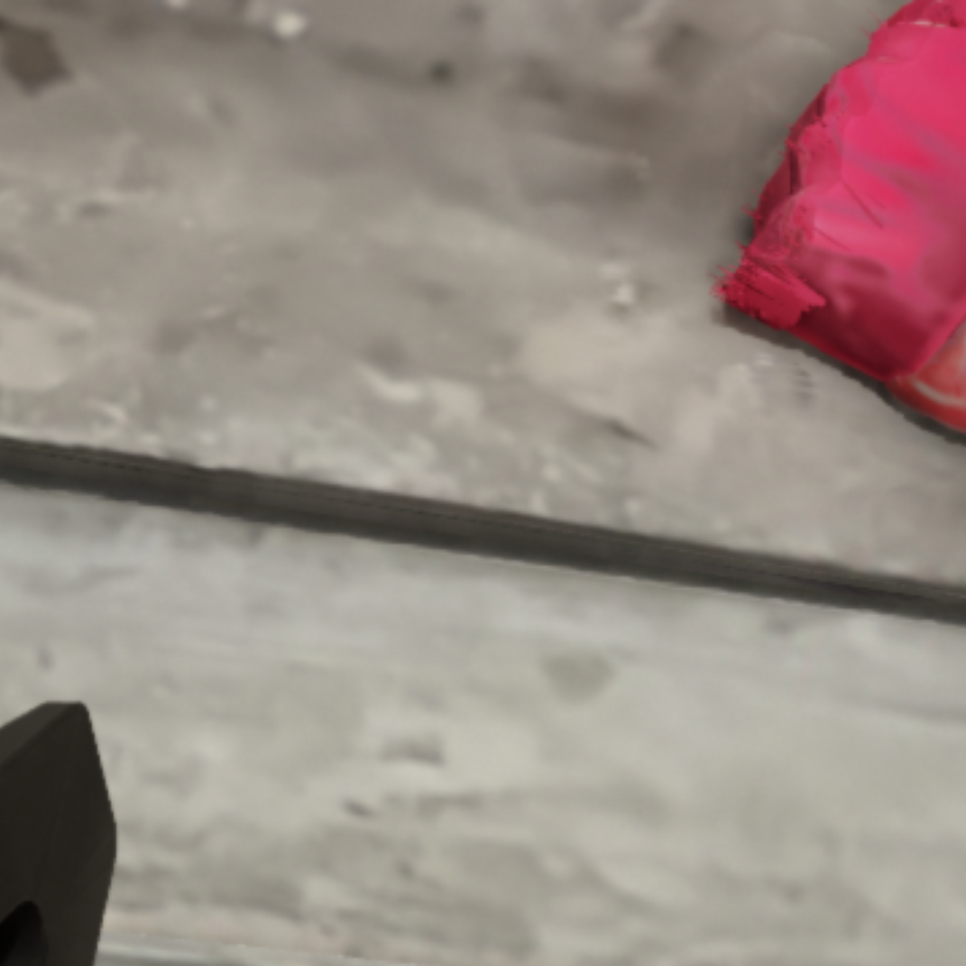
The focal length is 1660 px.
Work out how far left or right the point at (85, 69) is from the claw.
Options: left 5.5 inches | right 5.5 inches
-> left 5.5 inches
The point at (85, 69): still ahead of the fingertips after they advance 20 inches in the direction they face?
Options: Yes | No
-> No
